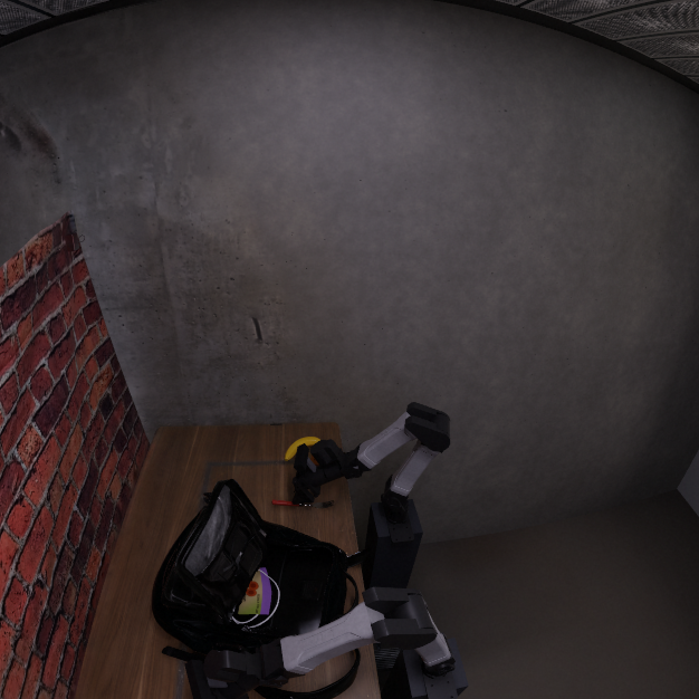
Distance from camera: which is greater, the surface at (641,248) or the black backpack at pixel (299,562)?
surface at (641,248)
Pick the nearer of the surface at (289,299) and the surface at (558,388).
surface at (289,299)
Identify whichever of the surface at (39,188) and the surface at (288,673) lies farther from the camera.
surface at (39,188)
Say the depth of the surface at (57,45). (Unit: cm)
86
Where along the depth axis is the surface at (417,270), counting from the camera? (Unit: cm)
141
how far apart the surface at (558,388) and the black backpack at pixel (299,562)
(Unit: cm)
136
